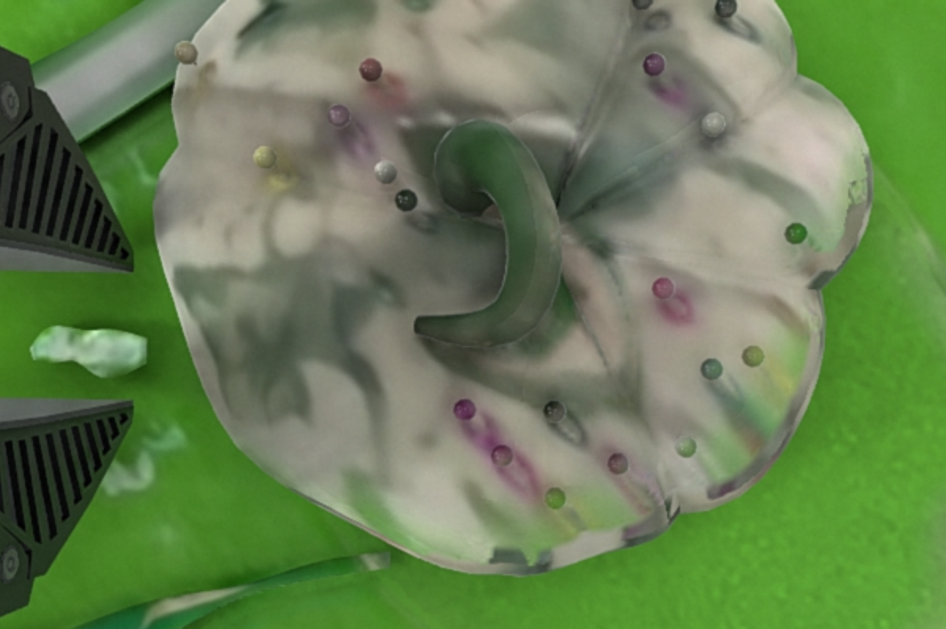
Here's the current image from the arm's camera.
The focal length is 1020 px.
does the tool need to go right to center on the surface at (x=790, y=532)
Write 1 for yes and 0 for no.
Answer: 1
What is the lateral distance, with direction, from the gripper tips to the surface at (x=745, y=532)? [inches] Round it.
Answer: right 5 in
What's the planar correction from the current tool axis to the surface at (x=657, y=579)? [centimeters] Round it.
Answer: right 12 cm and down 5 cm
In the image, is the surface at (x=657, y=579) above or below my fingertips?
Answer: below
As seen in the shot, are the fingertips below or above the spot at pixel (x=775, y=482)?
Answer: above
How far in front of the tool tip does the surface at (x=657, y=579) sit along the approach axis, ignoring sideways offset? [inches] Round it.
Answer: 1 in
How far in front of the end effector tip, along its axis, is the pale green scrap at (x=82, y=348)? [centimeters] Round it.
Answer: 1 cm
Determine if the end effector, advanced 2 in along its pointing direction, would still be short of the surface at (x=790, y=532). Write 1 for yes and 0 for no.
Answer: 0
